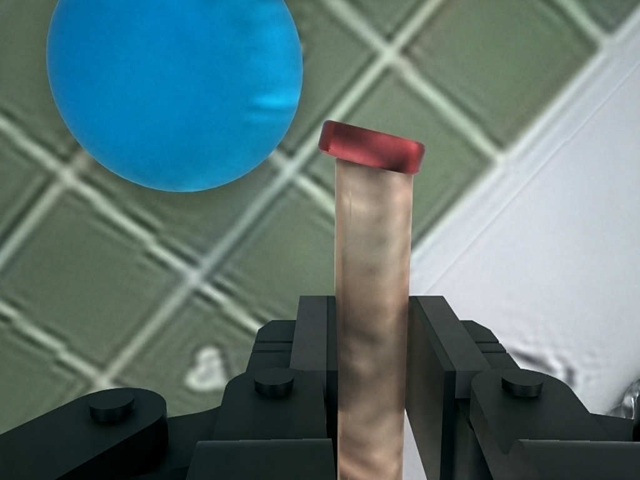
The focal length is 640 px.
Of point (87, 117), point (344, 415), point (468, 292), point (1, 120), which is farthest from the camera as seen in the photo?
point (468, 292)

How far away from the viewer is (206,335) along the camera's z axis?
213 mm

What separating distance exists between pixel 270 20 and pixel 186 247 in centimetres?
8.5

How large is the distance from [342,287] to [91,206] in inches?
4.61

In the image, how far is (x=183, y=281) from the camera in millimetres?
208

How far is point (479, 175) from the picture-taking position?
20.8cm

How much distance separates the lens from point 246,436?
67 millimetres

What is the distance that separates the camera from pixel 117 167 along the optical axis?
0.15m

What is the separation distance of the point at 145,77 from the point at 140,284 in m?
0.09

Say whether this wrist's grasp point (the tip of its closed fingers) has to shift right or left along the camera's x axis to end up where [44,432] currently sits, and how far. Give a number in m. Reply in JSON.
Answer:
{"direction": "left", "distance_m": 0.039}

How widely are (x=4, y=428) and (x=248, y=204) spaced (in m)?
0.11

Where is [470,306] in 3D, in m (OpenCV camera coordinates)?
(0.051, 0.023, 0.217)

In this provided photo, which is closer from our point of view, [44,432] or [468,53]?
[44,432]

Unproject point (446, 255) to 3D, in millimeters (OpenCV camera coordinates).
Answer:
(42, 5, 213)

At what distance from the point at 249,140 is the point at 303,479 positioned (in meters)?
0.11

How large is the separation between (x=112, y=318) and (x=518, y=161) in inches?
5.58

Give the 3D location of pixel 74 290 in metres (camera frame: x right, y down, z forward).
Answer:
(-0.079, 0.016, 0.207)

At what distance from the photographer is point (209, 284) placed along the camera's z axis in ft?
0.69

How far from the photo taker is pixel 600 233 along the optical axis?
21.5 cm

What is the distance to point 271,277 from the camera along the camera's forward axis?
0.690 ft

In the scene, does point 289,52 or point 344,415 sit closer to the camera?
point 344,415

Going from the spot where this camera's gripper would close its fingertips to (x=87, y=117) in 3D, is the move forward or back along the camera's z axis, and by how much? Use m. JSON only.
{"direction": "forward", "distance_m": 0.027}

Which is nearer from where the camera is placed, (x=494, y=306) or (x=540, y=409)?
(x=540, y=409)

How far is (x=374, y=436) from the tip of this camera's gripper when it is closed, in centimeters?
1.4

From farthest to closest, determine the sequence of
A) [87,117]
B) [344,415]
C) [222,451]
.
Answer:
1. [87,117]
2. [344,415]
3. [222,451]

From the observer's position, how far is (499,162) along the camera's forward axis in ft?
0.68

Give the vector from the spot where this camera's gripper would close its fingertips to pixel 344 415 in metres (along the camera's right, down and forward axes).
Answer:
(-0.005, 0.011, 0.002)
